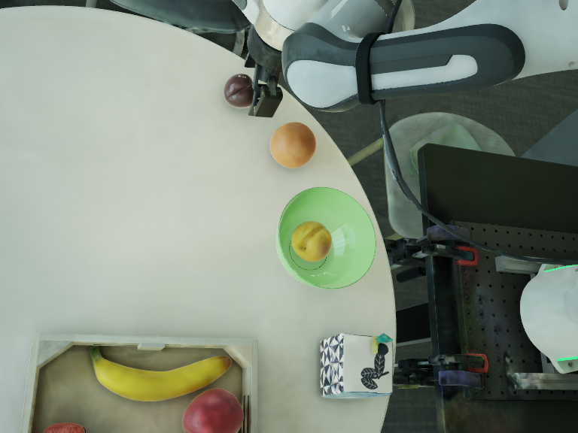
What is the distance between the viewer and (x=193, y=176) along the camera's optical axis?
883 mm

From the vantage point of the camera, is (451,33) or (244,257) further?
(244,257)

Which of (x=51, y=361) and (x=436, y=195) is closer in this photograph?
(x=51, y=361)

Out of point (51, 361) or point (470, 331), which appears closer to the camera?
point (51, 361)

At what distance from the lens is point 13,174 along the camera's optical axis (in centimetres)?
79.8

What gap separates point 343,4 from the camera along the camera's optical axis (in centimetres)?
61.7

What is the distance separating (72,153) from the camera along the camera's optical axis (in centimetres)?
83.3

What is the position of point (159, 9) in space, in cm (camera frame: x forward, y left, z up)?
(150.2, 33.6, 54.0)

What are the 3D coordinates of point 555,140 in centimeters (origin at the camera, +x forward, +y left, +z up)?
(179.6, -82.8, 23.5)

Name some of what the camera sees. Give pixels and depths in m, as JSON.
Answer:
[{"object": "round fruit", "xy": [291, 143], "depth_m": 0.879}, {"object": "yellow orange fruit", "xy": [312, 244], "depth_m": 0.848}, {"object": "printed cube", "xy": [343, 374], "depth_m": 0.781}, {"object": "yellow banana", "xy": [154, 383], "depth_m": 0.734}]

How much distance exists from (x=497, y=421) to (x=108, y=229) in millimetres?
688

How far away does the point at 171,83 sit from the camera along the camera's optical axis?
0.917 m

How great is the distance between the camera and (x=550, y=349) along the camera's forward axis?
93.4cm

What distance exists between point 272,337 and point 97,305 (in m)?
0.252

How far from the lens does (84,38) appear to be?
892mm

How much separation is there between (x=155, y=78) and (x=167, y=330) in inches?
15.51

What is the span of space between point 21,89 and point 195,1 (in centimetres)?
82.0

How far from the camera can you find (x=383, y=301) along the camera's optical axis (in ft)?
3.034
